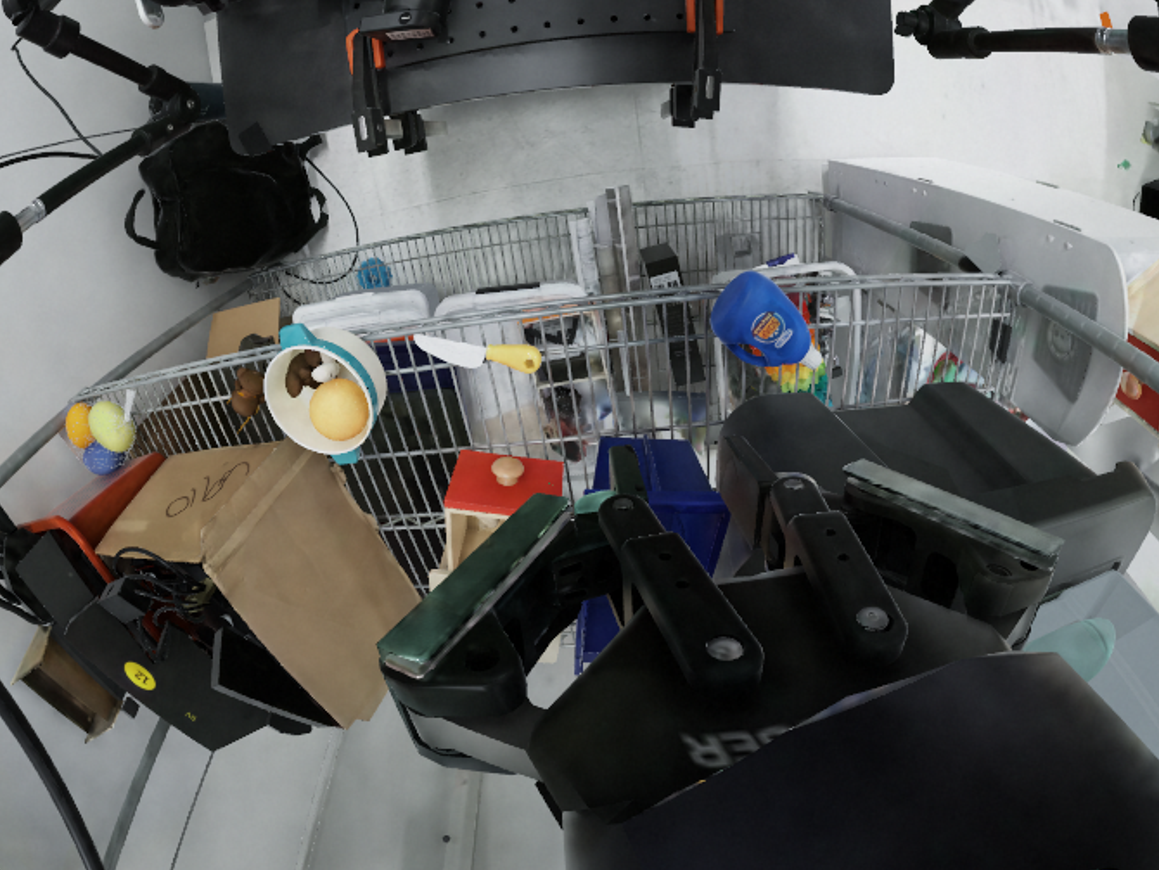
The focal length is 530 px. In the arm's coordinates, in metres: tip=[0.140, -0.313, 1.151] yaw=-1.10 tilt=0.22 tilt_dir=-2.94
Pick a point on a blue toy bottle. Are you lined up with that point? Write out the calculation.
Blue toy bottle: at (741, 312)
Spot straight below the gripper: (603, 175)
Gap right in the picture ≈ 0.102 m
Gap up in the picture ≈ -0.053 m
Picture right, in the arm's axes = (cos(yaw), sin(yaw)) = (cos(-1.10), sin(-1.10)) = (0.454, -0.891)
Picture up, in the arm's axes = (-sin(yaw), cos(yaw)) = (0.891, 0.454)
Move = gap right × picture right + gap up × picture up = 0.102 × (0.454, -0.891) + (-0.053) × (0.891, 0.454) = (-0.001, -0.115) m
New position = tip + move = (0.140, -0.313) + (-0.001, -0.115) = (0.139, -0.428) m
Length of the move = √((-0.001)² + (-0.115)²) = 0.115 m
Lined up (within 0.02 m)? 0.115 ≥ 0.02, so no
